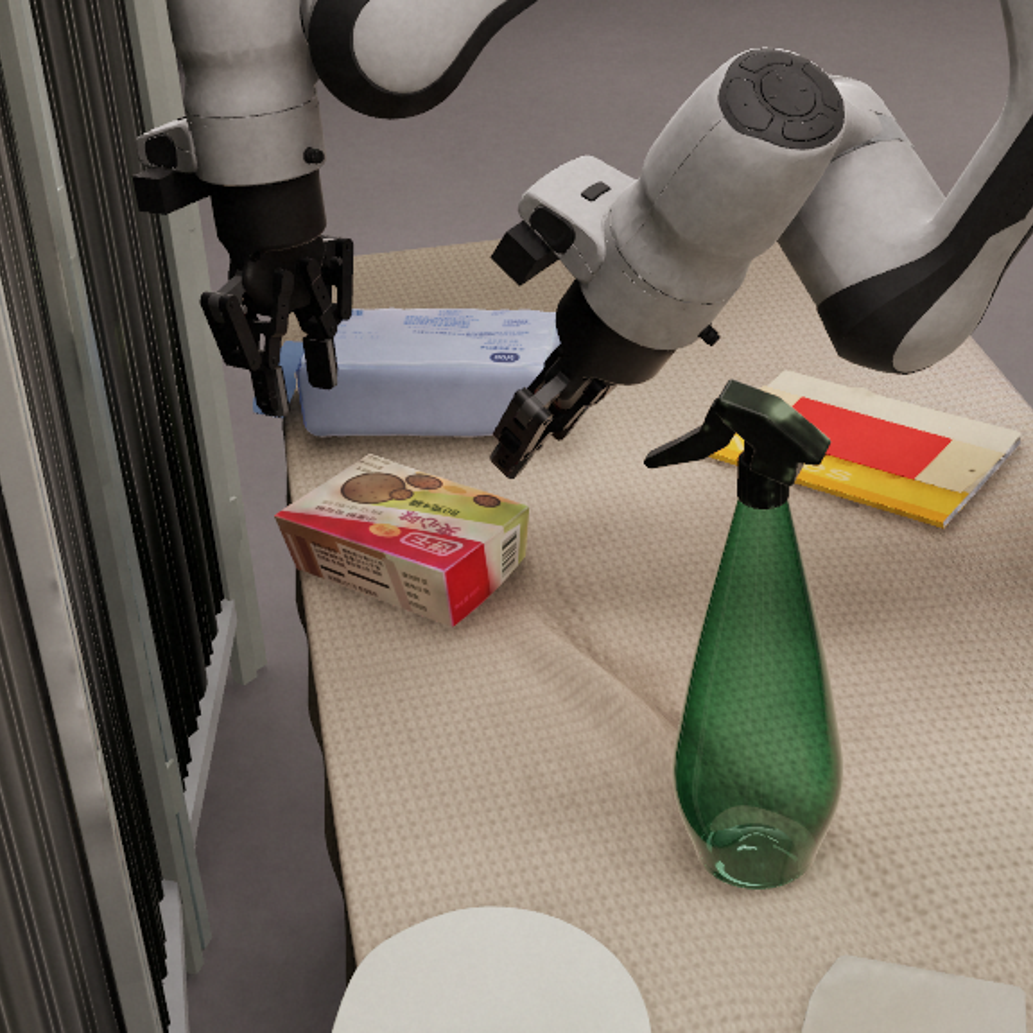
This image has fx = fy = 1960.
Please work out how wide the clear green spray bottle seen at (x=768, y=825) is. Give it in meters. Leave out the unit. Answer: 0.08
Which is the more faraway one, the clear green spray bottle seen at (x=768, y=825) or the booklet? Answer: booklet
